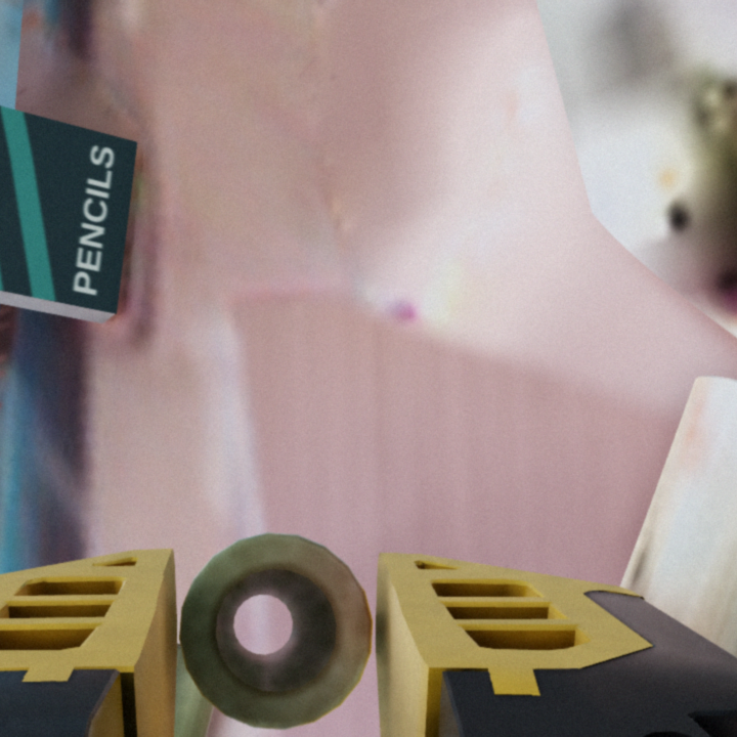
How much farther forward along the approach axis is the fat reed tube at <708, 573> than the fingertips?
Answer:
87 mm
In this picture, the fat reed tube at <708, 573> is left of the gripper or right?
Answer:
right
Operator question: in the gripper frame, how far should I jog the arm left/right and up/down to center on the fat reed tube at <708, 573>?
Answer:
right by 88 mm, down by 47 mm
